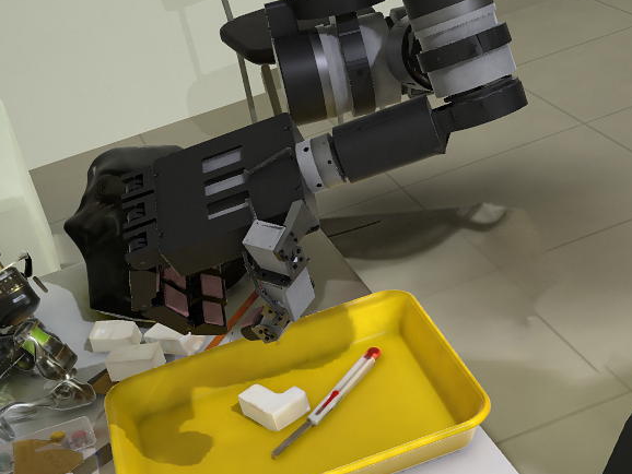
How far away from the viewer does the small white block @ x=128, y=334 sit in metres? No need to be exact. 1.4 meters
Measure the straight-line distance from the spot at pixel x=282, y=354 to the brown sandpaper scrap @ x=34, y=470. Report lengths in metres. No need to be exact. 0.3 meters
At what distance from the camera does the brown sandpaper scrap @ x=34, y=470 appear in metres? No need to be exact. 1.3 meters
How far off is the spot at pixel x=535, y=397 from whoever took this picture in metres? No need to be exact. 2.4 meters
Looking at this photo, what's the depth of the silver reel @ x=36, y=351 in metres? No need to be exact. 1.3 meters
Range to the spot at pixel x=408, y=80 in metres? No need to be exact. 1.1 meters
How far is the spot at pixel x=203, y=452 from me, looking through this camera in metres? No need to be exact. 1.2 meters
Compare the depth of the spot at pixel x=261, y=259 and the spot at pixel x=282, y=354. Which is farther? the spot at pixel x=282, y=354
